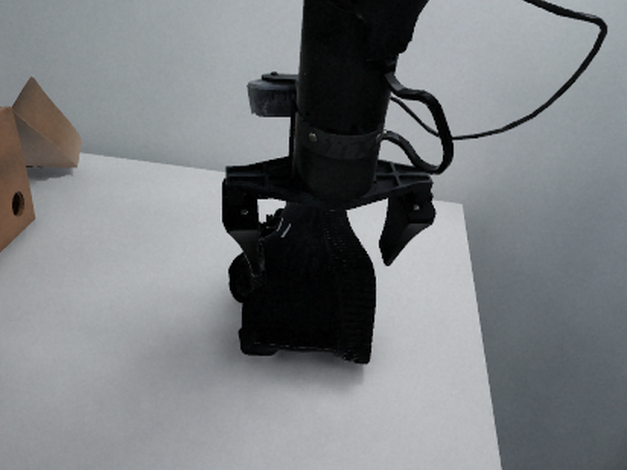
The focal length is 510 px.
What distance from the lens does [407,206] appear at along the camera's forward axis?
36.9cm

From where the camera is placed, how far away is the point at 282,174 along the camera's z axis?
35.0 cm

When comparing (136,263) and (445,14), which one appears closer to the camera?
(136,263)

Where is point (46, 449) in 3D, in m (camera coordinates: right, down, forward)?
(-0.157, 0.128, 0.332)

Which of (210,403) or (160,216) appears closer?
(210,403)

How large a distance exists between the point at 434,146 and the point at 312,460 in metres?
0.527

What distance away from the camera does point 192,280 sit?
51.6 cm

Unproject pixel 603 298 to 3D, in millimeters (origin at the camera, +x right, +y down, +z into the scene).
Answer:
(471, 105, 771)

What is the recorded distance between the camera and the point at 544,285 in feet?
2.575

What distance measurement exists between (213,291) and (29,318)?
145 mm

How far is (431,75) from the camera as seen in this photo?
69.7 centimetres

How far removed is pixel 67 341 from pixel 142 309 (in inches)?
2.44

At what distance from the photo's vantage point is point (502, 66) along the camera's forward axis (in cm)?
66.9

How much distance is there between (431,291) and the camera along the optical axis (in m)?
0.513

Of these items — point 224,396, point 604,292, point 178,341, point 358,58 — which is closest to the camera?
point 358,58

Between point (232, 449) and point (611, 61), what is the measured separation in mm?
658

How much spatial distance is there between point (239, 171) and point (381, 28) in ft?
0.477

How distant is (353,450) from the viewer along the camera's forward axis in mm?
329

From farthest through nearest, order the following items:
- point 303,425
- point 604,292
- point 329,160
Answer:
1. point 604,292
2. point 303,425
3. point 329,160

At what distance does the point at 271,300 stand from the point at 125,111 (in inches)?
22.51

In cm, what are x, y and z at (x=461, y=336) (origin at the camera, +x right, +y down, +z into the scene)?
(13.4, 9.2, 44.3)

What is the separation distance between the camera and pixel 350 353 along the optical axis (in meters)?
0.376
